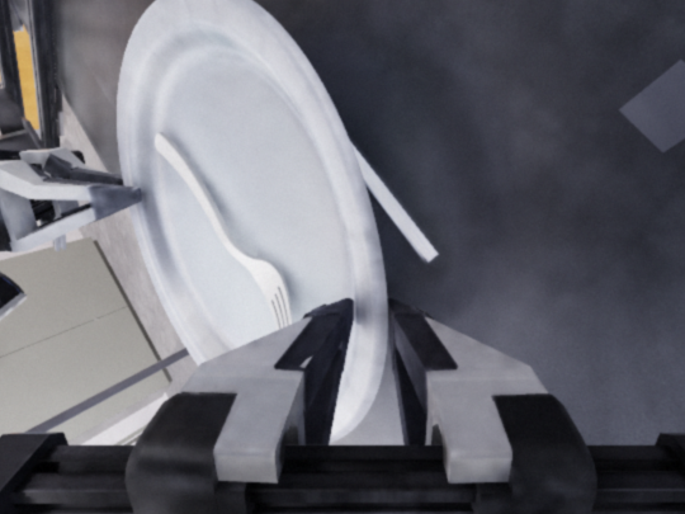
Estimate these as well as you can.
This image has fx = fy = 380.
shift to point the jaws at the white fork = 5.0 cm to the left, 3.3 cm down
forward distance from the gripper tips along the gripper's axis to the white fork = 4.6 cm
